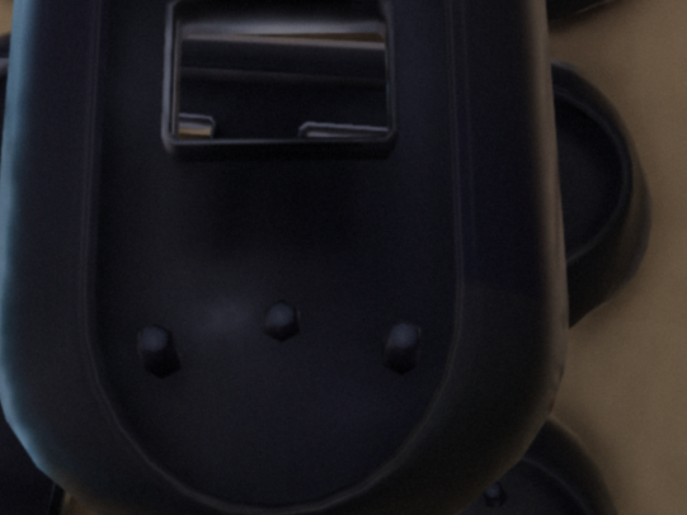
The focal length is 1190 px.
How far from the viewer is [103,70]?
12.6cm

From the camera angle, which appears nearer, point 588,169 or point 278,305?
point 278,305

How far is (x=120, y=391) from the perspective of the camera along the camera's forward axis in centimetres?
12.8

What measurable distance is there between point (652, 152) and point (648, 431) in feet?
0.18

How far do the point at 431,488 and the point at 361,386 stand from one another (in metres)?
0.02

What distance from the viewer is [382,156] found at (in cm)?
13.9

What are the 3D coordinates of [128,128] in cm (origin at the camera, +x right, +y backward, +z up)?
(-2.5, -14.1, 1.5)

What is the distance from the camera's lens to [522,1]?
5.38 inches

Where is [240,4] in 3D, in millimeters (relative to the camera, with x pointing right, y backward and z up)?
(-12, -144, 30)

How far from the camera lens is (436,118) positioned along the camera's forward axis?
0.14 m

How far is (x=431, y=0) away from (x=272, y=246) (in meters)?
0.04

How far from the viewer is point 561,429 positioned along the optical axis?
0.20 metres

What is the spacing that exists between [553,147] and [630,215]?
0.09m

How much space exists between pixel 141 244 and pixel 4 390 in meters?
0.02

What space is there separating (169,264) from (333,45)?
0.12m

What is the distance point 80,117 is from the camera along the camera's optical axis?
12.4 centimetres

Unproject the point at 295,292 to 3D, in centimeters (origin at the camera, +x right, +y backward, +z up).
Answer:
(-0.5, -13.3, -0.4)

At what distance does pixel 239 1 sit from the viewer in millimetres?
144

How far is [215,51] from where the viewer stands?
0.24 meters
